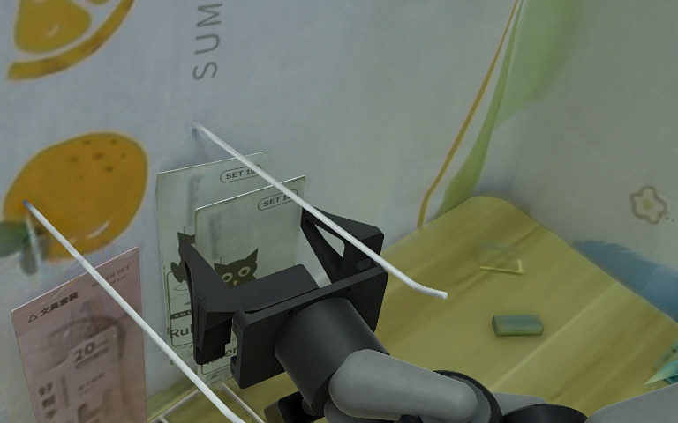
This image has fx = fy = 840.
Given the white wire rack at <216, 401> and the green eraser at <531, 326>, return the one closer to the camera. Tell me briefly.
Going with the white wire rack.
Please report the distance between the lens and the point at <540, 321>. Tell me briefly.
Maybe 32.9 in.
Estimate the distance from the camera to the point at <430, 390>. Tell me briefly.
The point at <430, 390> sits about 17.8 in away.
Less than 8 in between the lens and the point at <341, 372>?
No
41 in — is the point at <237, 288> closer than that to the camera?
Yes
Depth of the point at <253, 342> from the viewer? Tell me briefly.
Somewhere near 19.5 in.
